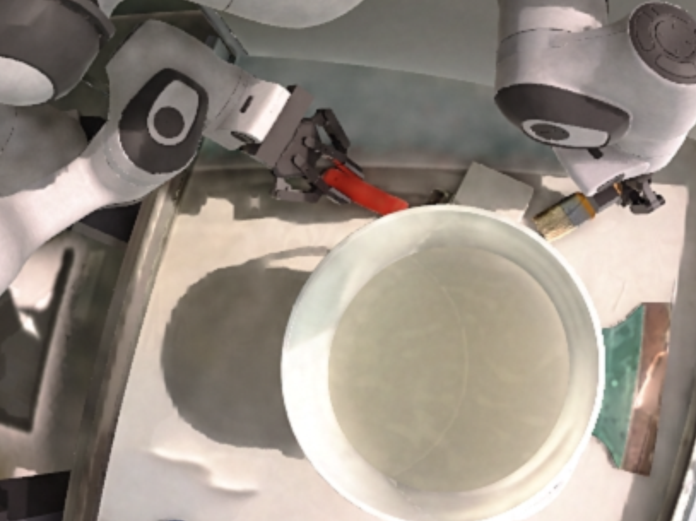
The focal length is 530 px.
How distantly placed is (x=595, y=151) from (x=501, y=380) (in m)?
0.23

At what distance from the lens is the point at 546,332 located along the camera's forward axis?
0.45 meters

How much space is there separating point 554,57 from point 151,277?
640mm

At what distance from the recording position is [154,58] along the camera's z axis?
490 millimetres

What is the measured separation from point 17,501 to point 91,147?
0.60 m

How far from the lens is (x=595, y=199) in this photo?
46.7 centimetres

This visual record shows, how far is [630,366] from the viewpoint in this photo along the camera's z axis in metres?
0.57

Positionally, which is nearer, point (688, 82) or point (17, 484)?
point (688, 82)

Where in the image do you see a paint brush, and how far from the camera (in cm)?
(575, 205), 63.3 cm

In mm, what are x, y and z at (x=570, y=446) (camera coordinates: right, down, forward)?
(168, 136, 354)

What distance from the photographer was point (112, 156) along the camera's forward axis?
48.8 cm

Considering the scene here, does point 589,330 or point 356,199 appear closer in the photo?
point 589,330

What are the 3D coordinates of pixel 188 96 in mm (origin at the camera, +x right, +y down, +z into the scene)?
(-157, -166, 496)

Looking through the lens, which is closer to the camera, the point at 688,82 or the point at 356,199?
the point at 688,82

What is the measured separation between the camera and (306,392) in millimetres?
436

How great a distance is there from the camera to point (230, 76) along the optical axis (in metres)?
0.55

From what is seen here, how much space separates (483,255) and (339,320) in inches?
5.86

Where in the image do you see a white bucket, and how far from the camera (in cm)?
(452, 325), 47.4 cm

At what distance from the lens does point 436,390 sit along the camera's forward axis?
1.522 feet
